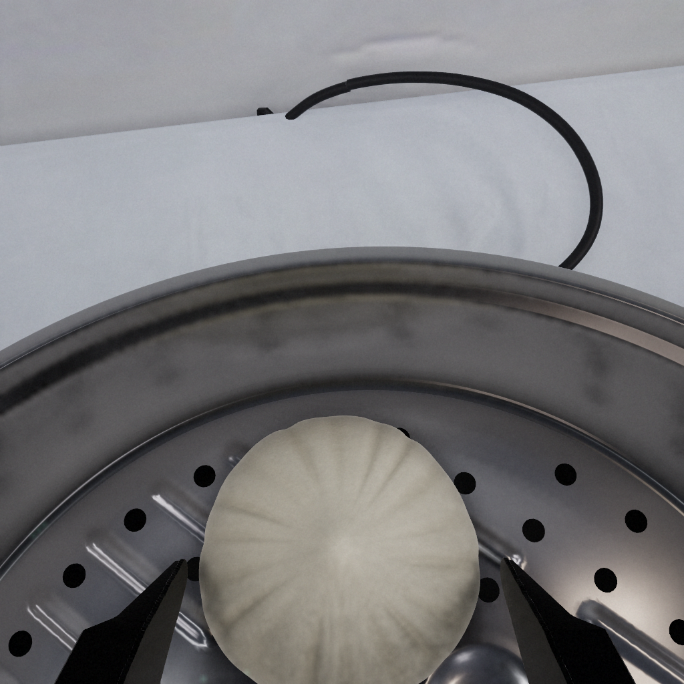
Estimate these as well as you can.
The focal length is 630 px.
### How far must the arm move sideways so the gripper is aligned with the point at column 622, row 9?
Right 17.4 cm.

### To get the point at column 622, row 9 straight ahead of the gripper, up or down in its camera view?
Up.

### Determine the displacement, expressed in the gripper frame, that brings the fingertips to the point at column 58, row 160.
Left 18.3 cm, up 9.8 cm and forward 27.3 cm.

